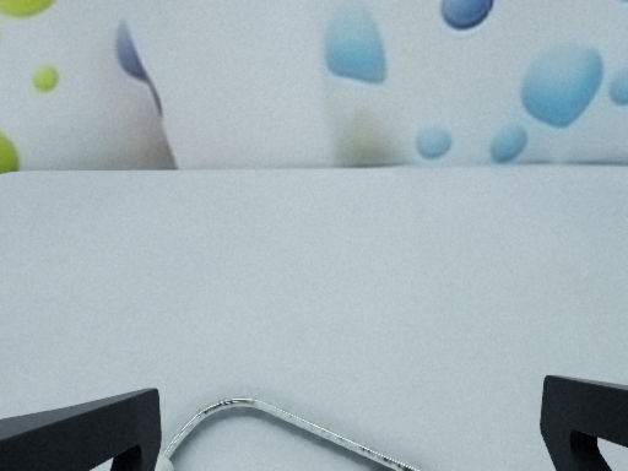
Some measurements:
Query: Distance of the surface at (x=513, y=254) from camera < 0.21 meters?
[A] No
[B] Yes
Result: [A]
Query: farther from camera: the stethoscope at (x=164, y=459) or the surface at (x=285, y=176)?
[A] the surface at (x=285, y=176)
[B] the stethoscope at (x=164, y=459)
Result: [A]
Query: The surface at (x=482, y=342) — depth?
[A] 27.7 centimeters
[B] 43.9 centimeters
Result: [A]
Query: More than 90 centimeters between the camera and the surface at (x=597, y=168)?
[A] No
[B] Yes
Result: [A]
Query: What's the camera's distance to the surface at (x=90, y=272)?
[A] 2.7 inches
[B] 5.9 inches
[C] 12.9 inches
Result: [C]
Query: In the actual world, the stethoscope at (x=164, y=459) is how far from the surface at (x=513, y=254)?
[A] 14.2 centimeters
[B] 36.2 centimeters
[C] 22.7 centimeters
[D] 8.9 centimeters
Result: [C]
